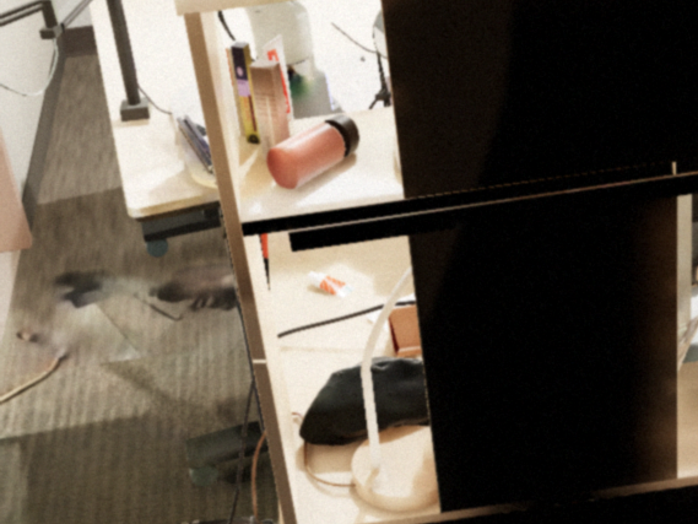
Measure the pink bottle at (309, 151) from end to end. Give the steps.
True size ≈ 12.0 cm
Opposite edges: (271, 175), (355, 124)
Size in the image = sqrt((355 - 271)^2 + (175 - 124)^2) = 98 px
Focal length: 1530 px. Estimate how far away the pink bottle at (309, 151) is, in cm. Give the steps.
Depth = focal length * true size / size in the image = 1530 * 12.0 / 98 = 187.3 cm
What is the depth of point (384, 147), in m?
1.830
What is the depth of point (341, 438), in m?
2.116
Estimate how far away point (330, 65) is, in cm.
324.6
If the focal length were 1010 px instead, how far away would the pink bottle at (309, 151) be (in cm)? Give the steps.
Depth = focal length * true size / size in the image = 1010 * 12.0 / 98 = 123.7 cm
